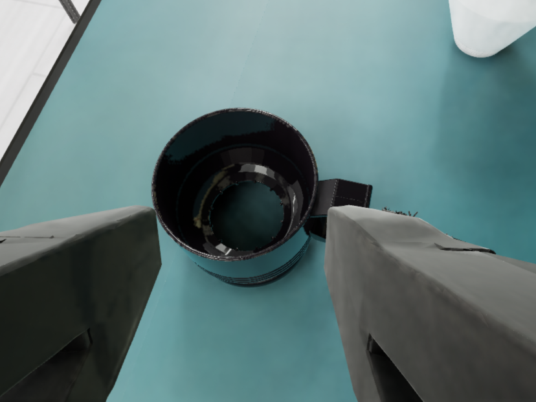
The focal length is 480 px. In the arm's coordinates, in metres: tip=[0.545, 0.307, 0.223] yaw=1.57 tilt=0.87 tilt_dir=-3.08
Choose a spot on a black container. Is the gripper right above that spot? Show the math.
Black container: pixel (287, 161)
Going straight down, the gripper lands at: (287, 347)
Gap right in the picture ≈ 0.003 m
Gap up in the picture ≈ 0.090 m
Picture right, in the arm's axes = (cos(yaw), sin(yaw)) = (cos(1.57), sin(1.57)) = (0.001, 1.000)
Picture up, in the arm's axes = (-sin(yaw), cos(yaw)) = (-1.000, 0.001)
Move = gap right × picture right + gap up × picture up = 0.003 × (0.001, 1.000) + 0.090 × (-1.000, 0.001) = (-0.090, 0.003) m
Goal = tip + move = (0.545, 0.307) + (-0.090, 0.003) = (0.455, 0.310) m
Distance to move = √((-0.090)² + 0.003²) = 0.090 m
Lined up (within 0.02 m)? 0.090 ≥ 0.02, so no
